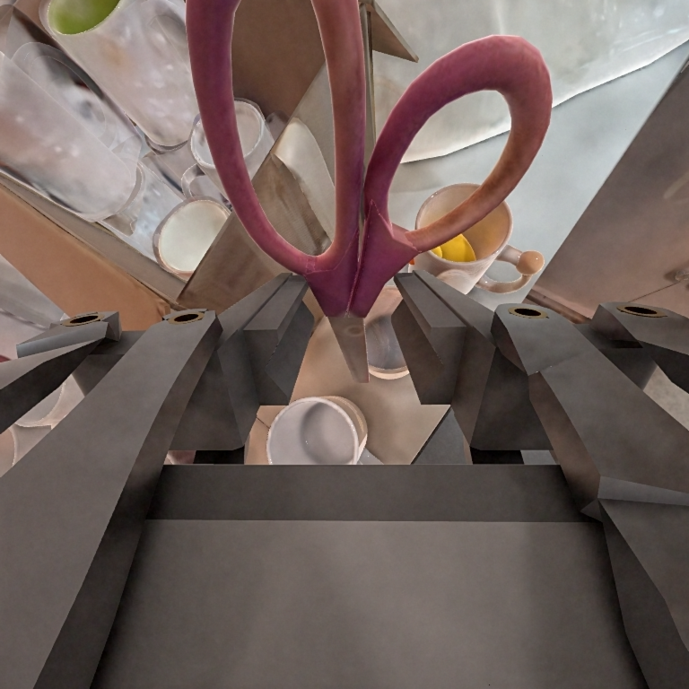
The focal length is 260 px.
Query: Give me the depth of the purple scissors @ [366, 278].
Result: 9.6cm
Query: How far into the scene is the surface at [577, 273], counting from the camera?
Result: 78.4cm
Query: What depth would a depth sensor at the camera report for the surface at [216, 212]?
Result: 31.4cm
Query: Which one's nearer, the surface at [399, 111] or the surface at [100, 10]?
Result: the surface at [399, 111]
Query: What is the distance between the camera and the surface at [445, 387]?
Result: 6.3cm
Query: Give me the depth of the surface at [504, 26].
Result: 27.5cm
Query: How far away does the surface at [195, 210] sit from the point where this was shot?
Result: 31.2cm
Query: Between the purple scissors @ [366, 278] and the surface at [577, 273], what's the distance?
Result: 98.9cm
